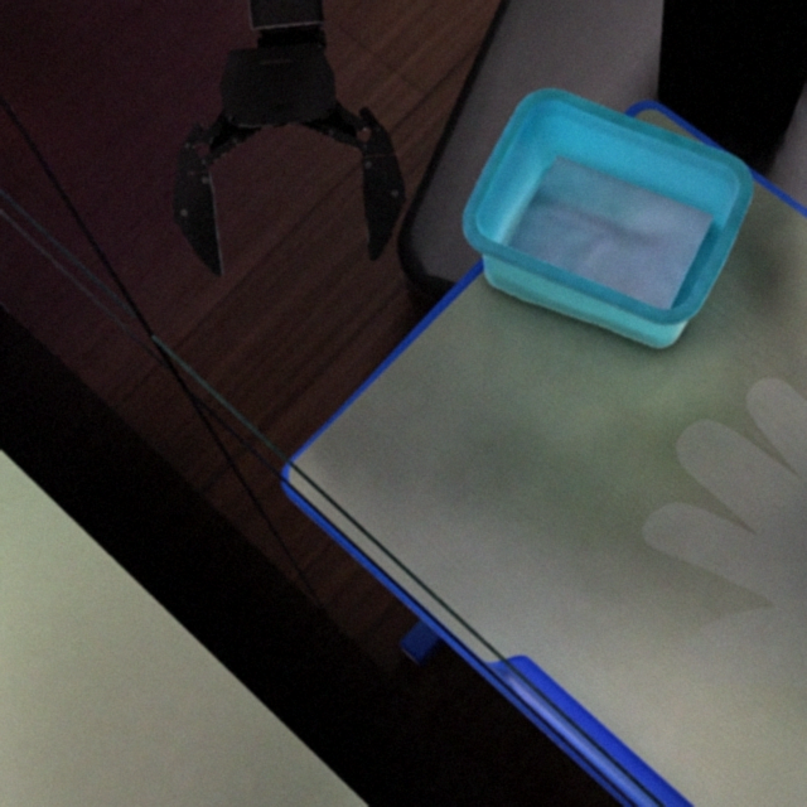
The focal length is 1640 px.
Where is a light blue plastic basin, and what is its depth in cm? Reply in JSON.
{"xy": [550, 121], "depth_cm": 130.3}
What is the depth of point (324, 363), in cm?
211.2
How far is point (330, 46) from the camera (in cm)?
226.7
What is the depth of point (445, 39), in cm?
224.9
